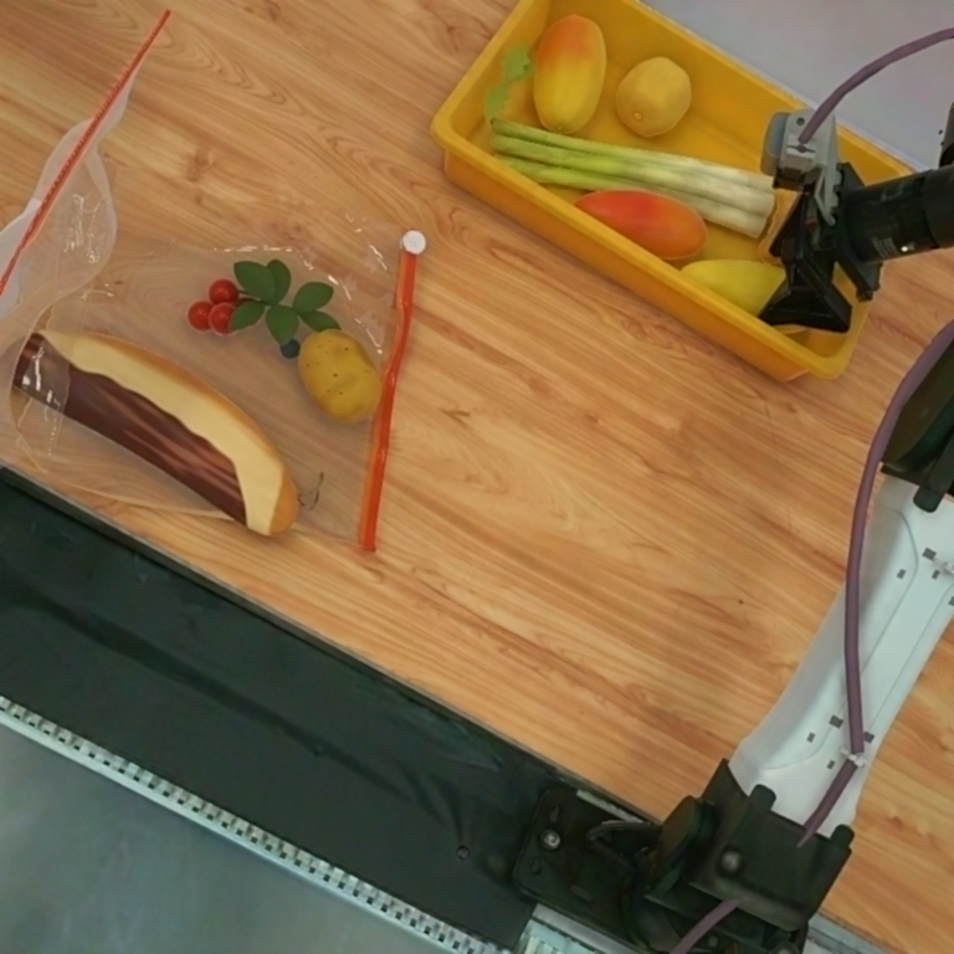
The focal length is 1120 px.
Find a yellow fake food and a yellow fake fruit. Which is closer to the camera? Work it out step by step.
Yellow fake food: pixel (353, 388), depth ~ 78.5 cm
Yellow fake fruit: pixel (642, 92), depth ~ 97.2 cm
Depths: 78.5 < 97.2
Closer: yellow fake food
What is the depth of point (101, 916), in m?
0.656
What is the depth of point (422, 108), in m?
0.962
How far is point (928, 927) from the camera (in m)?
0.795
